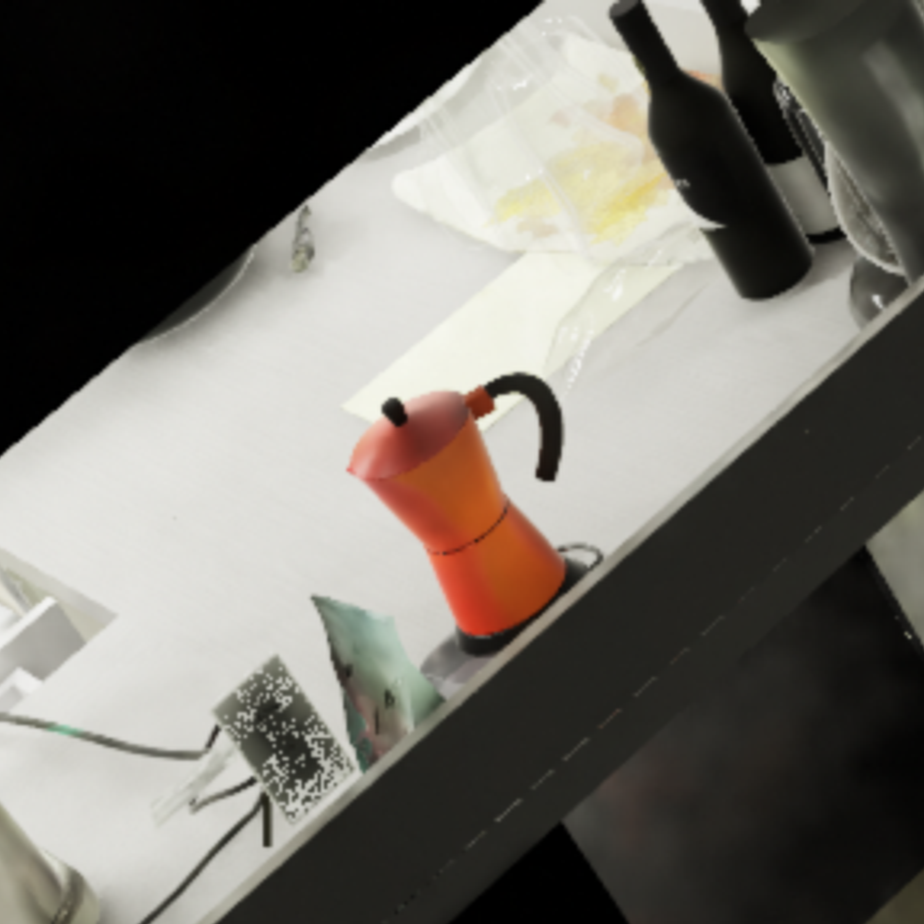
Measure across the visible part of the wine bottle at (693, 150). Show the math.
Real span ≈ 7.2 cm
Edges: (664, 167), (740, 124)
Span in pixels = √((740 - 664)² + (167 - 124)²) = 87 px
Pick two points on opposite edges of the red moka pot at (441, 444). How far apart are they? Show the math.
Real span ≈ 18.6 cm
Edges: (424, 394), (560, 586)
Span in pixels = √((560 - 424)² + (586 - 394)²) = 235 px
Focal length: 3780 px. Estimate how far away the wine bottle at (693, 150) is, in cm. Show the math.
Distance from the camera = focal length · real span / span in pixels = 3780 · 7.2 / 87 = 312.8 cm
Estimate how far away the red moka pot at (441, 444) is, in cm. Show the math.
Distance from the camera = focal length · real span / span in pixels = 3780 · 18.6 / 235 = 299.2 cm
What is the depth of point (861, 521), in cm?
293.7
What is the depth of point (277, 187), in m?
2.637
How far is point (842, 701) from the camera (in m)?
3.774
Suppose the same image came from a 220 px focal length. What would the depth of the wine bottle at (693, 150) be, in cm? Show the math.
Distance from the camera = focal length · real span / span in pixels = 220 · 7.2 / 87 = 18.2 cm
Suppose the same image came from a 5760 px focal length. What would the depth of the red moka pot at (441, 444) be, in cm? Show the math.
Distance from the camera = focal length · real span / span in pixels = 5760 · 18.6 / 235 = 455.9 cm
